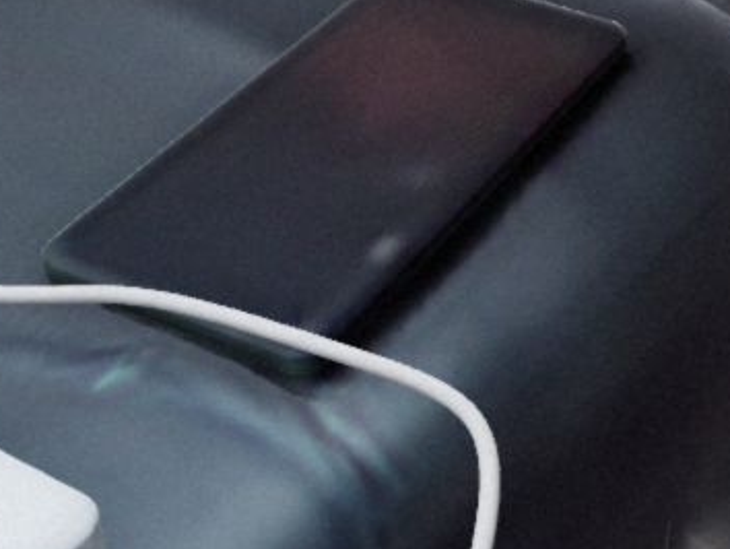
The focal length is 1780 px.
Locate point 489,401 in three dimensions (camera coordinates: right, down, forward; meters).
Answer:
(0.030, 0.030, 0.421)

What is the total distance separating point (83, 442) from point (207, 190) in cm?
8.2

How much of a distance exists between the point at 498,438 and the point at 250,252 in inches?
2.89

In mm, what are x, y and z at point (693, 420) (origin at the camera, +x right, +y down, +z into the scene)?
(100, 44, 538)

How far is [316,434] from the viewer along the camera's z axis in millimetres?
395

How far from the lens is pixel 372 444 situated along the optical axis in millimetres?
399

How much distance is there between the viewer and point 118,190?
0.442 meters

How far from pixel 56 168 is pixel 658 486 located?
0.202 meters

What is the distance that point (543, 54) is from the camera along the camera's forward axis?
48.9cm

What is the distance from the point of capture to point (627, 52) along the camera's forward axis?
50.9 centimetres

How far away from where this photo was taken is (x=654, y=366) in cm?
49.3

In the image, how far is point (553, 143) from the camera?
47.5cm

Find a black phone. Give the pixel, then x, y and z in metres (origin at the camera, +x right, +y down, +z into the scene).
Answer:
[312,232], at (-0.012, -0.010, 0.426)

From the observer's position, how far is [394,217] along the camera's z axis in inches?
16.94

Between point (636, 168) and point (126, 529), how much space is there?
0.182 meters
